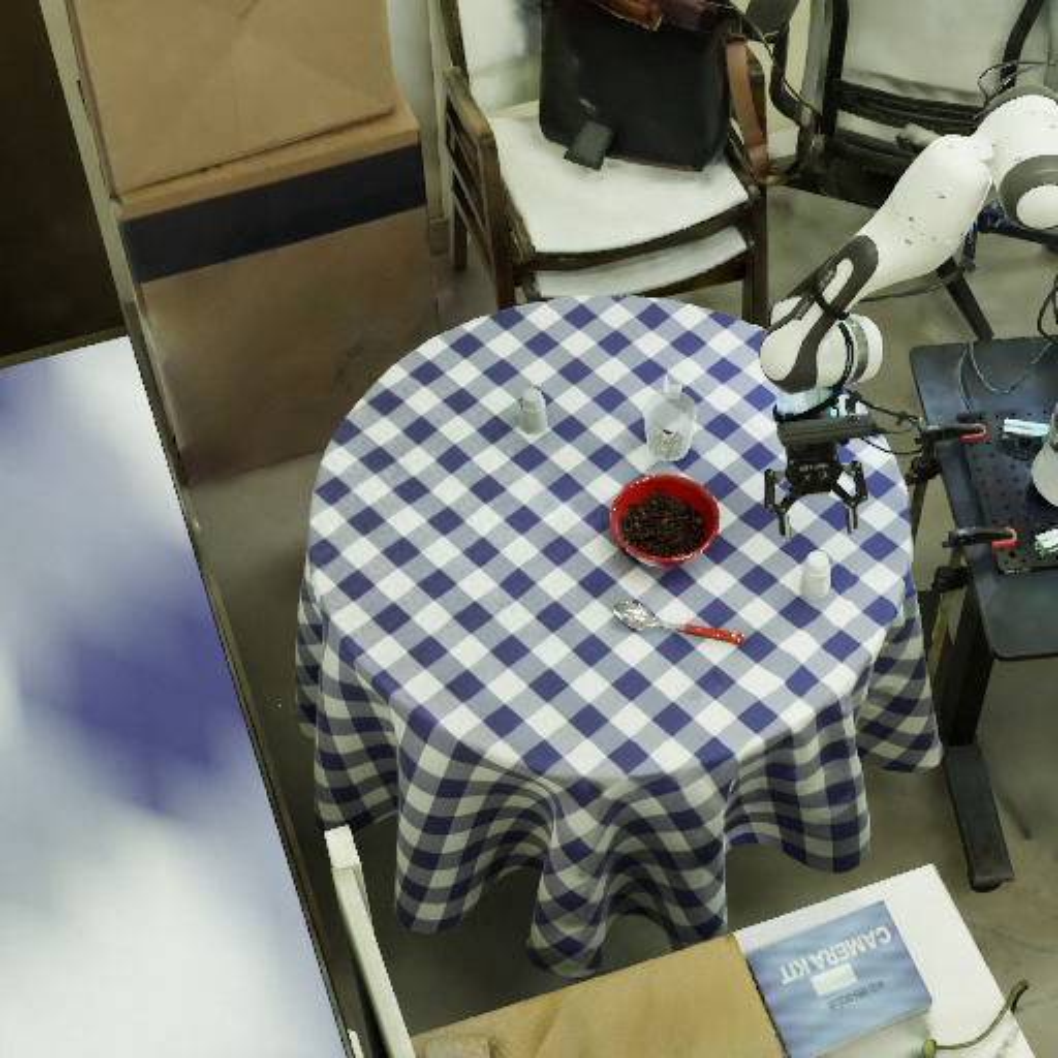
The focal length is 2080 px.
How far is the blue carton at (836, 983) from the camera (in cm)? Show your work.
Physical span ≈ 19.8 cm
Edges: (768, 1013), (909, 952)
Span in pixels = √((909 − 768)² + (1013 − 952)²) = 154 px
Depth = focal length × physical span / span in pixels = 2080 × 19.8 / 154 = 267.4 cm
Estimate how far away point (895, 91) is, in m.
3.940
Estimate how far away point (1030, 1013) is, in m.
3.429
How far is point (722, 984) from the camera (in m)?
2.592
